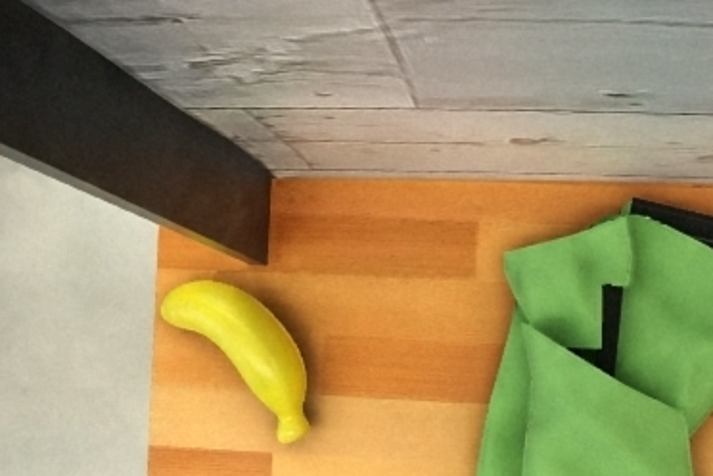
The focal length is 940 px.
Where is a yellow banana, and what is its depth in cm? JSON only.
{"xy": [238, 323], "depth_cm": 44.0}
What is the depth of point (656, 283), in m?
0.441
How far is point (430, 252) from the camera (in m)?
0.463
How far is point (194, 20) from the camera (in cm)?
26.4
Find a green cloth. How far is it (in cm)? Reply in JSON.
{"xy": [614, 311], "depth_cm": 43.2}
